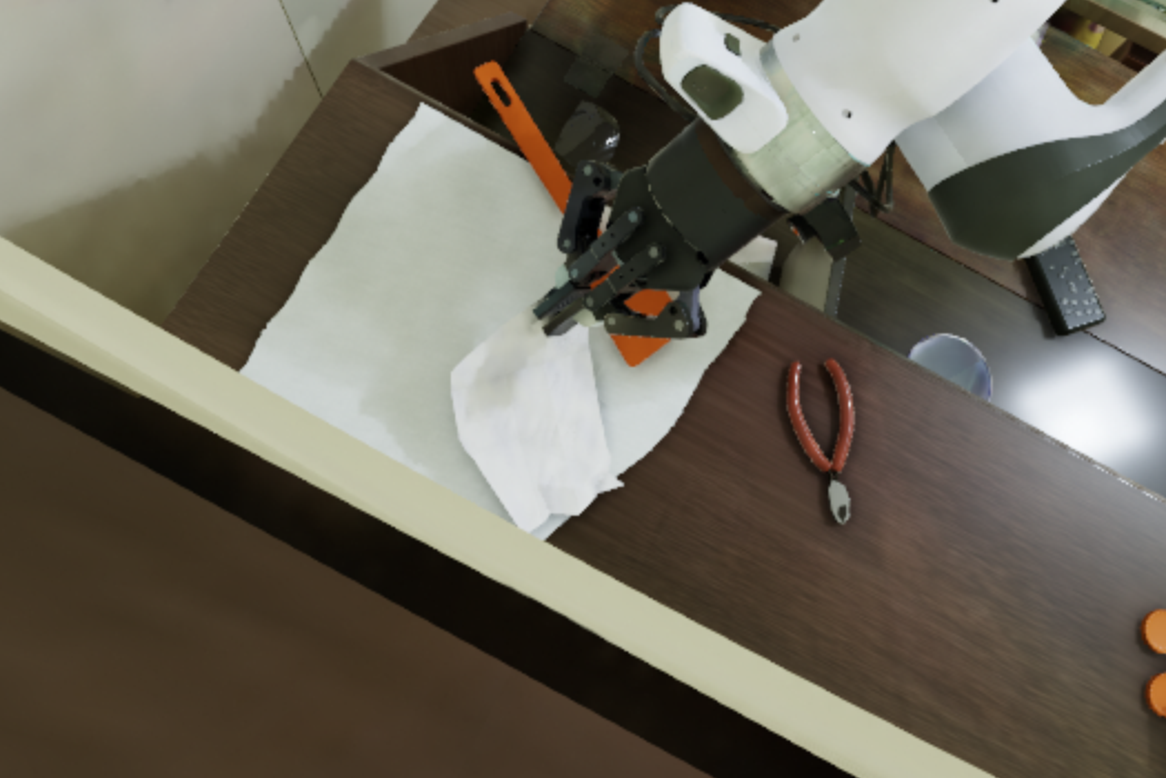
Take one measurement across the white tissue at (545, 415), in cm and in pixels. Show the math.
Real span ≈ 14.1 cm
Opposite edges: (490, 335), (598, 493)
Span in the image = √((598 - 490)² + (493 - 335)²) = 191 px
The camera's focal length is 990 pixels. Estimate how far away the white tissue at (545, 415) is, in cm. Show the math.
Depth = focal length · real span / span in the image = 990 · 14.1 / 191 = 73.1 cm
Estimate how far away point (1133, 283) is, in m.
1.103
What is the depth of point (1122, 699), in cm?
73.2
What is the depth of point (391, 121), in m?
0.769
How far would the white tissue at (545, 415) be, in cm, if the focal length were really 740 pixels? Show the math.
Depth = focal length · real span / span in the image = 740 · 14.1 / 191 = 54.6 cm
